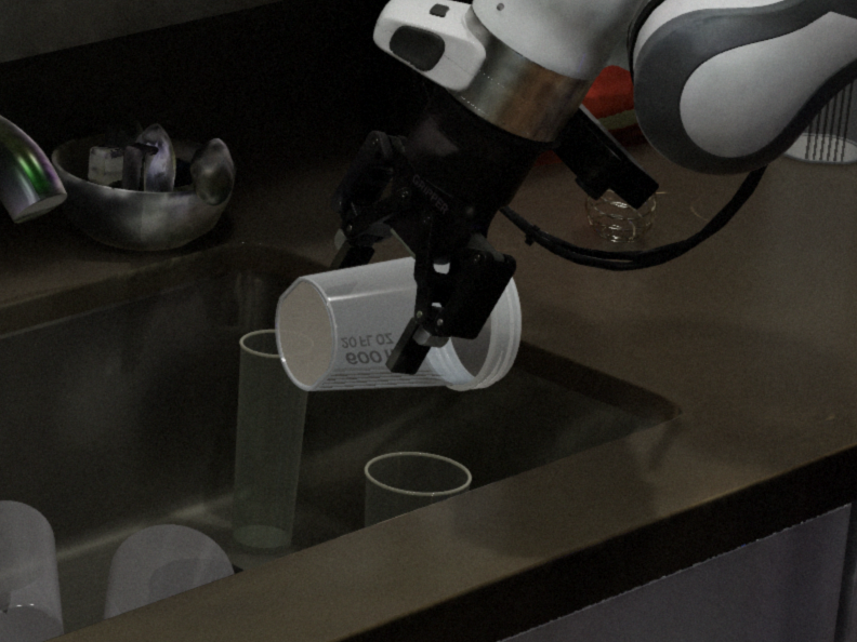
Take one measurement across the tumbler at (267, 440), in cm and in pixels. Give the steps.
Actual size ≈ 4.4 cm
Edges: (235, 440), (301, 442)
Apparent size = √((301 - 235)² + (442 - 440)²) = 66 px
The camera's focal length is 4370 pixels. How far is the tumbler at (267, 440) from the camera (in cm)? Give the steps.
Distance = focal length · actual size / apparent size = 4370 · 4.4 / 66 = 291.3 cm
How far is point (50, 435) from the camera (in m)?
2.902
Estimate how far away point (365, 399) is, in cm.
297.4
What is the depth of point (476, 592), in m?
2.479
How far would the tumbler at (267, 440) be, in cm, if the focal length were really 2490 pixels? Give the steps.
Distance = focal length · actual size / apparent size = 2490 · 4.4 / 66 = 166.0 cm
